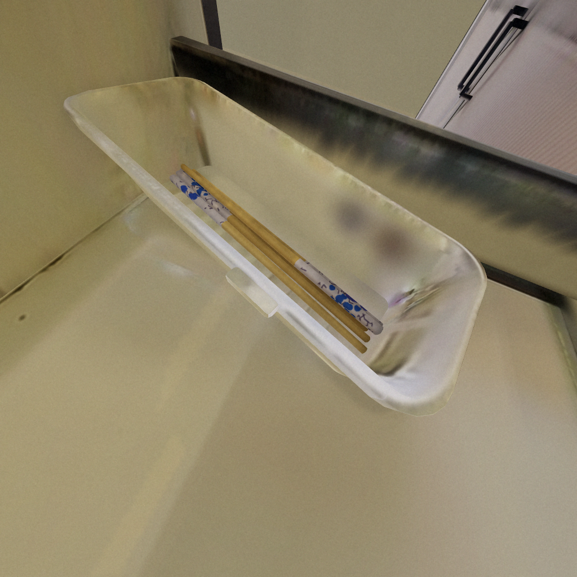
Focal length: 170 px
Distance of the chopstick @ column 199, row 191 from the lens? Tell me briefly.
Its depth is about 15.6 cm.
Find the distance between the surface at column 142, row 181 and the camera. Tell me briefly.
About 8.2 cm from the camera.
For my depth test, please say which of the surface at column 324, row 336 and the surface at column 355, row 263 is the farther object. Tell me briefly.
The surface at column 355, row 263 lies farther out.
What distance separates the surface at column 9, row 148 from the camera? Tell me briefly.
9.2 cm or so.
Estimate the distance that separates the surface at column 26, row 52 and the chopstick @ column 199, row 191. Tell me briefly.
Straight line: 9.2 cm.
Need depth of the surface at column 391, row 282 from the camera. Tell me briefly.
Close to 12.7 cm.
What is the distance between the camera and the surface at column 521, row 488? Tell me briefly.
10.1 cm or so.
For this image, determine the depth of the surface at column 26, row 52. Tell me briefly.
8.6 cm from the camera.
